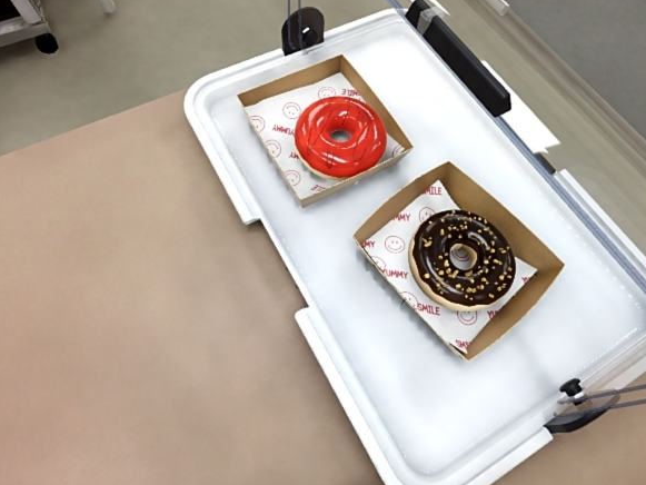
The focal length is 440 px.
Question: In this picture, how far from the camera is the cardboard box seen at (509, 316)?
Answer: 14.6 inches.

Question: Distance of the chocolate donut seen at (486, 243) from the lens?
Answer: 15.1 inches.

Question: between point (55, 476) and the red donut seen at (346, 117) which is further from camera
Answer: The red donut seen at (346, 117).

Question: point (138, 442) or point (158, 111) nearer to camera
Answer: Point (138, 442).

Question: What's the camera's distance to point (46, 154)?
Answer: 18.1 inches.

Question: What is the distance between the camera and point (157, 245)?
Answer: 16.5 inches.

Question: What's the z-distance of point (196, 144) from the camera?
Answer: 18.4 inches.

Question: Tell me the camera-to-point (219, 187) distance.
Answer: 17.6 inches.

